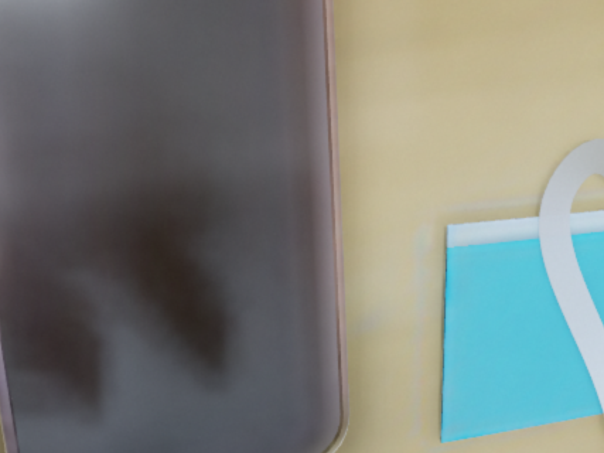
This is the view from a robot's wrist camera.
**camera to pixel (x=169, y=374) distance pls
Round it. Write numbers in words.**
twenty-four centimetres

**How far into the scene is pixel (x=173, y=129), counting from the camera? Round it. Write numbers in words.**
twenty-two centimetres

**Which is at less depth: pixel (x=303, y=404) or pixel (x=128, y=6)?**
pixel (x=128, y=6)

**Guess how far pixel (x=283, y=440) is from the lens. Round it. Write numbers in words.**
twenty-five centimetres

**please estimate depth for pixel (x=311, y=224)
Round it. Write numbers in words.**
twenty-four centimetres

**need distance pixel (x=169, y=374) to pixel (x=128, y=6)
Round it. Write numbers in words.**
eight centimetres

